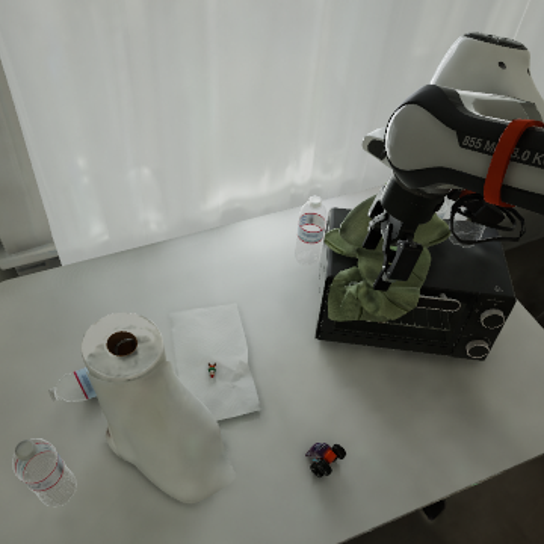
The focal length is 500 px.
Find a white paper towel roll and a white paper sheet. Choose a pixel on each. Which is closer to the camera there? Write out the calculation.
White paper towel roll: pixel (142, 429), depth ≈ 80.8 cm
White paper sheet: pixel (234, 396), depth ≈ 101.0 cm
Comparison: 80.8 < 101.0
Closer: white paper towel roll
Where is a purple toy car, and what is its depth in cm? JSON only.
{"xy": [325, 457], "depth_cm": 88.1}
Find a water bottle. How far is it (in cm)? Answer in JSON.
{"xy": [40, 473], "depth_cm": 76.2}
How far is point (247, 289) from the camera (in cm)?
119.7
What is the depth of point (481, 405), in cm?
101.4
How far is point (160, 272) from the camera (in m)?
1.23
